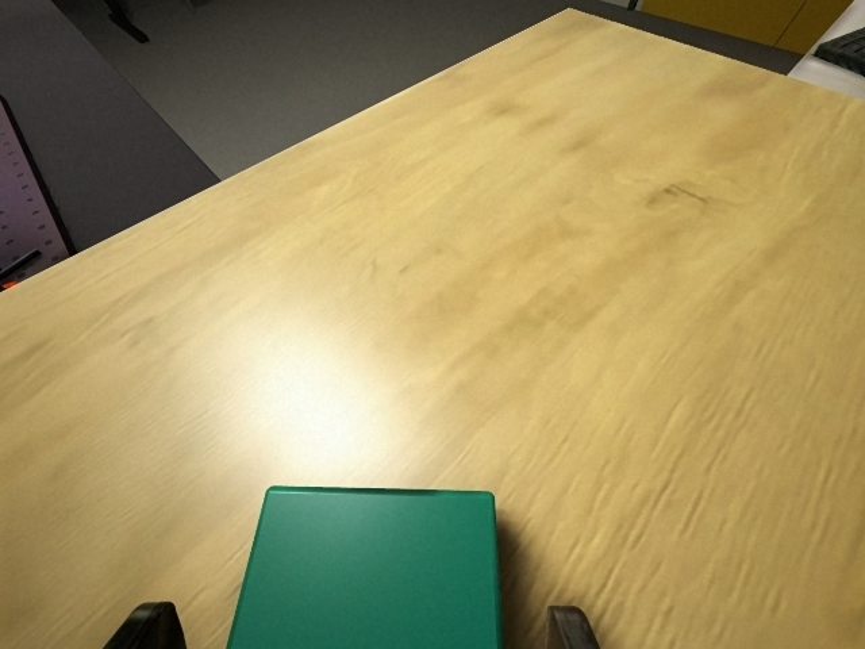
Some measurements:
1. how much sideways and how much vertical for the gripper to target the spot at (x=810, y=349)
Reply in plain English.
175 mm to the right and 44 mm up, then it's aligned.
2. how far should the hand go to the side and up or down to be in front of the spot at (x=688, y=95)
Answer in a sentence.
Move 201 mm to the right and 191 mm up to align with the spot at (x=688, y=95).
3. Where along the depth axis is the spot at (x=810, y=349), counting from the camera? Tell me briefly.
Looks like 137 mm.
4. Measure the sideways offset of the spot at (x=569, y=365) from the jaws. Tell me briefly.
About 73 mm to the right.
5. how far in front of the tool tip is the spot at (x=688, y=95), along the approach
Tell me briefly.
The spot at (x=688, y=95): 199 mm.
6. How much does the wrist need to advance for the fingertips to be even with the spot at (x=569, y=365)? Tell me briefly.
About 59 mm along the axis.
